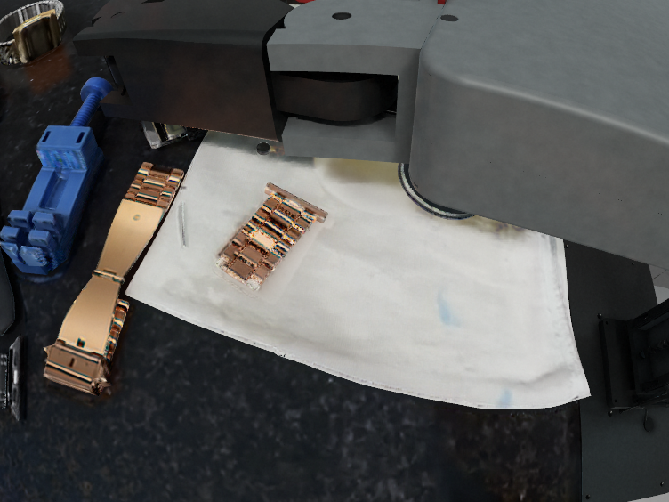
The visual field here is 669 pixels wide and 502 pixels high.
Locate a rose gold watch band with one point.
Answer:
[152, 185]

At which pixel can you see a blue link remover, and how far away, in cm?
(46,246), 13.8 cm

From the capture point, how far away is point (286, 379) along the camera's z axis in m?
0.147

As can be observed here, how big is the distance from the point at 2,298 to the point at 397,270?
0.549 feet

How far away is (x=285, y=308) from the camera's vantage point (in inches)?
6.18

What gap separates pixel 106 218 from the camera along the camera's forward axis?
16.5 centimetres

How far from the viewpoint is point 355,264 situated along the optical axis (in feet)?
0.563

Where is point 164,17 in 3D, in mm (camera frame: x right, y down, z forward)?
(-61, -81, 123)

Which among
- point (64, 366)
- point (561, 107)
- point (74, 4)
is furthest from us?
point (74, 4)

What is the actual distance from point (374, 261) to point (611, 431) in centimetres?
66.7

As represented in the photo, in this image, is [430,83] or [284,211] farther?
[284,211]

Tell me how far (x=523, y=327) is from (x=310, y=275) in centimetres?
9.6

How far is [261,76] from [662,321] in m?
0.767

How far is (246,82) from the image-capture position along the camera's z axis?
118mm

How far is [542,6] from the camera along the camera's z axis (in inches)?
4.41

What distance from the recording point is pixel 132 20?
12.6 centimetres

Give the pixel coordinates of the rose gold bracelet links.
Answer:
[266, 243]

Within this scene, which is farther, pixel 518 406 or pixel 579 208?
pixel 518 406

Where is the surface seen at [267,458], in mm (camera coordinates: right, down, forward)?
(-24, 72, 132)

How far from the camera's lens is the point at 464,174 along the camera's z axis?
0.348 feet
